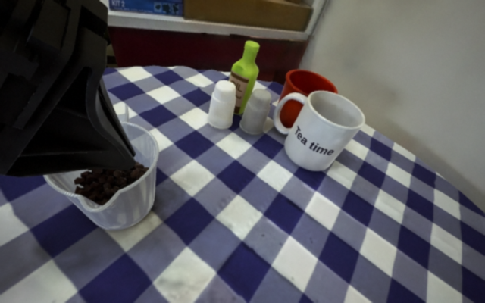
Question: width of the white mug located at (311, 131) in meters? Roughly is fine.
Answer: 0.12 metres.

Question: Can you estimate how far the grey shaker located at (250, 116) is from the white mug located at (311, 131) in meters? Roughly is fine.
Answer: 0.10 metres.

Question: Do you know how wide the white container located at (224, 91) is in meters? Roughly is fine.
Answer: 0.04 metres.

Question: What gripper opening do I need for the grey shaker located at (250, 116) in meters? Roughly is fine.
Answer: 0.04 metres.

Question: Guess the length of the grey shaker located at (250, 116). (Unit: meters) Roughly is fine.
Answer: 0.08 metres.

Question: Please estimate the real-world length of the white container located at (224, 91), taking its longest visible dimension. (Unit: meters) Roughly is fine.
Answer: 0.08 metres.

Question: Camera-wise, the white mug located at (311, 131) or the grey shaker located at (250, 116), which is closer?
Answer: The white mug.

